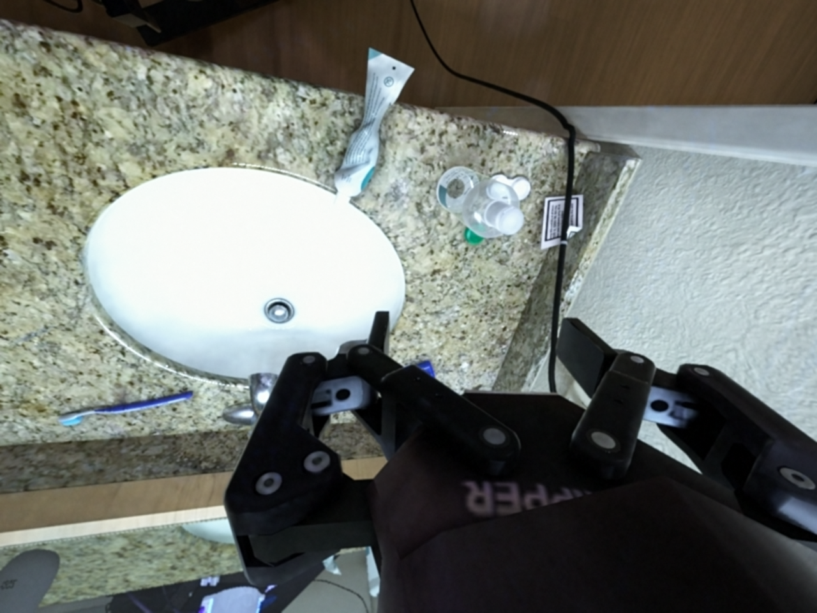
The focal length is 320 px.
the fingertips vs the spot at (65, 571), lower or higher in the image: Higher
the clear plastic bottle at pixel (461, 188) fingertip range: 230 mm
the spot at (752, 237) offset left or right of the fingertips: Right by 282 mm
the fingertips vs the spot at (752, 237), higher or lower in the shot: Lower
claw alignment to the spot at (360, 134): Left by 91 mm, up by 113 mm
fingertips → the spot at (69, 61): 440 mm
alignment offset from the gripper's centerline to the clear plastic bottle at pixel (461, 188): Right by 23 mm, up by 57 mm
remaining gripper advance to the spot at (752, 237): 142 mm
